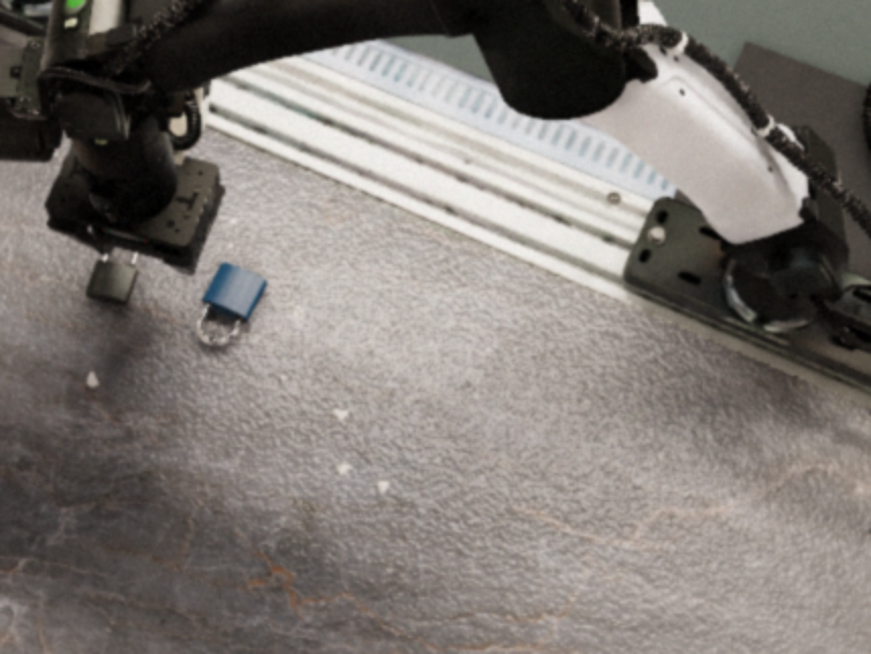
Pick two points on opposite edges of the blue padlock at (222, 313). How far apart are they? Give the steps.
Physical size ~ 6.2 cm
Endpoints: (207, 343), (246, 270)
Apparent size = sqrt((246 - 207)**2 + (343 - 270)**2) = 83 px
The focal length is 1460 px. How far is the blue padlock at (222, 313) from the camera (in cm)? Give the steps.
Depth = focal length * physical size / apparent size = 1460 * 6.2 / 83 = 109.1 cm
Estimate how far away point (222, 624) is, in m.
0.97
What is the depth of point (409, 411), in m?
1.03
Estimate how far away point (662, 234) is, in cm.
104.2
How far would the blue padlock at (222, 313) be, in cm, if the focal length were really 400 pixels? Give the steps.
Depth = focal length * physical size / apparent size = 400 * 6.2 / 83 = 29.9 cm
